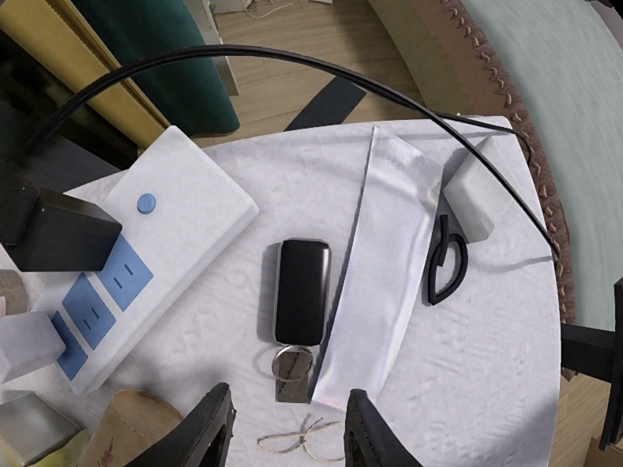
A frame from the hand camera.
Prompt: Could you work out the distance between the black cable at 347,74 and the black car key at 301,254, in metres?
Response: 0.093 meters

Prompt: Depth to the white strip at 374,330, please. (in metres)
Response: 0.159 meters

Prompt: Which is nearer in depth, the black cable at 347,74 or the black car key at 301,254?
Response: the black cable

